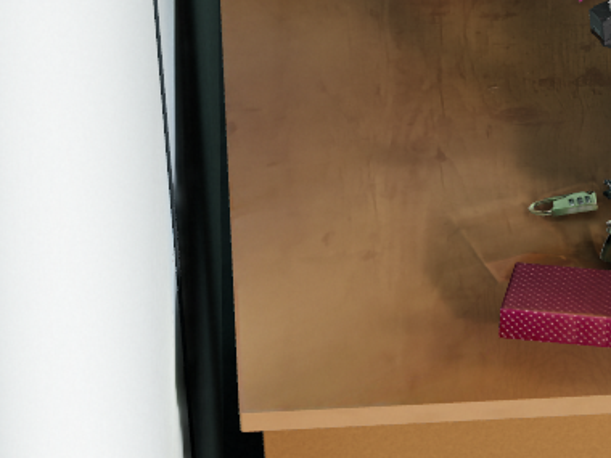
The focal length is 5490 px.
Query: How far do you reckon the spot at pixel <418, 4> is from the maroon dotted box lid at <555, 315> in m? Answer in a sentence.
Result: My estimate is 0.59 metres.
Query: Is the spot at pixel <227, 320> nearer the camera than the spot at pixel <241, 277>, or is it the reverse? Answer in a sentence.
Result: That would be the spot at pixel <241, 277>.
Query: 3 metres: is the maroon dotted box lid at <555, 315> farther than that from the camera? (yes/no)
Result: yes
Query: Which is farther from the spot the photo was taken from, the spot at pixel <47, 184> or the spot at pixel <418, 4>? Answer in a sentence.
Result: The spot at pixel <418, 4> is the more distant one.
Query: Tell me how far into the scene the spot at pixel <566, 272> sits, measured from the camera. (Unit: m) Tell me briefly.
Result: Maybe 4.31 metres.
